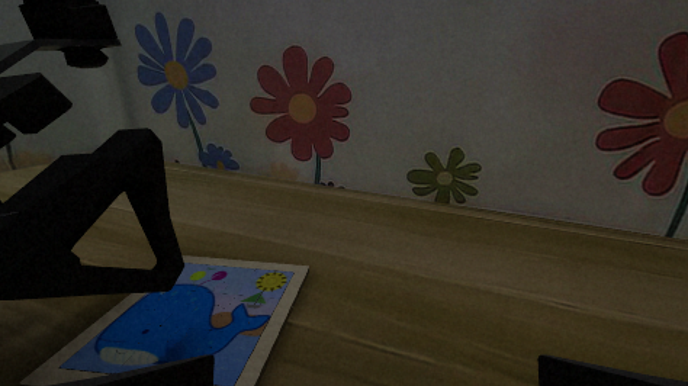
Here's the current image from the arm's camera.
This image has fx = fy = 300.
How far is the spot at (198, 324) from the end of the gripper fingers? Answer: 14.0 cm
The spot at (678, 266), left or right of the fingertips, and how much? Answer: 28.0 cm right
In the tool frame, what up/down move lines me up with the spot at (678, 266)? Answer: 1.3 cm down
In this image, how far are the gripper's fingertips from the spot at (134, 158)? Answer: 11.6 cm
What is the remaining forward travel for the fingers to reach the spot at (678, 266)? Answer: 18.2 cm
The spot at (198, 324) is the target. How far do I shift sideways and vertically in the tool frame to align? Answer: 10.6 cm left; 2.3 cm down
